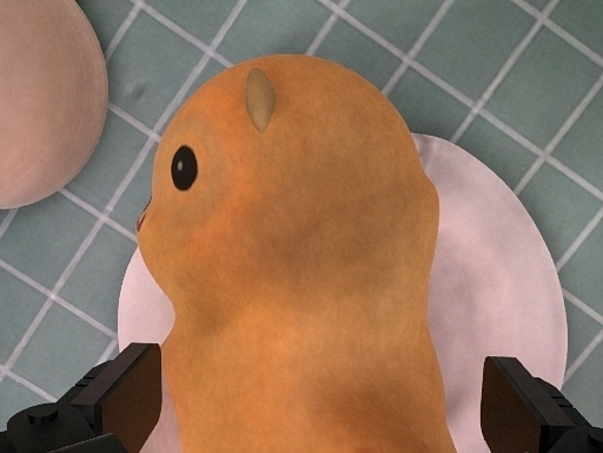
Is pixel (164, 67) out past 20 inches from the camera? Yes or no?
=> no
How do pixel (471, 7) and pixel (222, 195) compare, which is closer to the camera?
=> pixel (222, 195)
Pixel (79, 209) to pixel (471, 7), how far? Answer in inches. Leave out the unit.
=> 8.1
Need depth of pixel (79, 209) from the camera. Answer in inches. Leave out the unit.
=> 10.1
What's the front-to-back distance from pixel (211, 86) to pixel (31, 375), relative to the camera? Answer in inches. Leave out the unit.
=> 4.4
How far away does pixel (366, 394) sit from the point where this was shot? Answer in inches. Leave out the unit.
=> 6.4
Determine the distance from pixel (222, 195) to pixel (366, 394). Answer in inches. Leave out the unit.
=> 2.9
